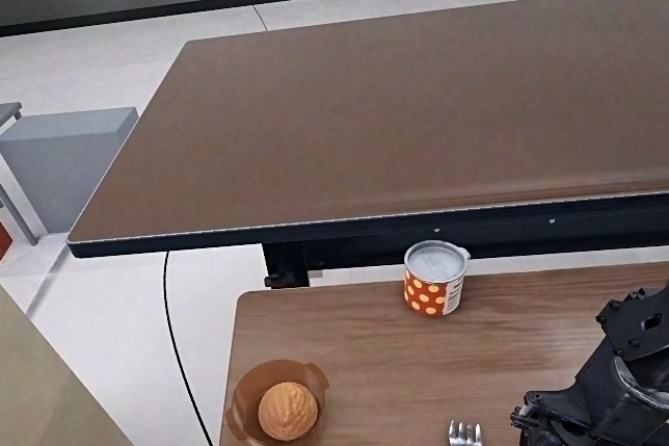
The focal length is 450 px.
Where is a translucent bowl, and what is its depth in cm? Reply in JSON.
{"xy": [264, 381], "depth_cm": 44.7}
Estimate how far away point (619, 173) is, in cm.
48.8
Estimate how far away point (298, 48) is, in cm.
93.1
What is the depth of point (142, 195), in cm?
56.7
